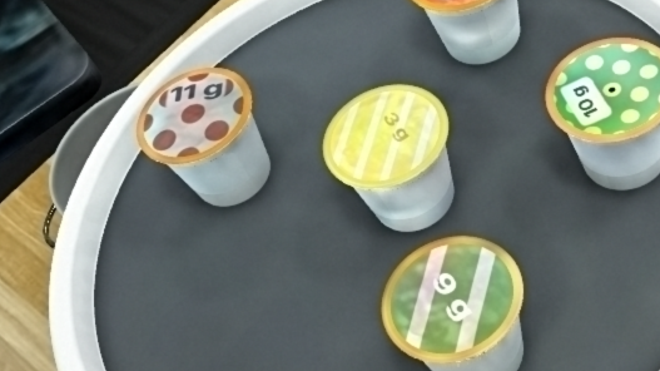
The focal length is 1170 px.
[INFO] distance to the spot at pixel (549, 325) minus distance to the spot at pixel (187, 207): -10 cm
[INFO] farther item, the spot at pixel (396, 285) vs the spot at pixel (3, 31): The spot at pixel (3, 31)
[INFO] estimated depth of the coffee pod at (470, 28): 50 cm
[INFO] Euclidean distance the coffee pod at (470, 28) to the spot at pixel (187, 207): 15 cm
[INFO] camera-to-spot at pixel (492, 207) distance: 48 cm
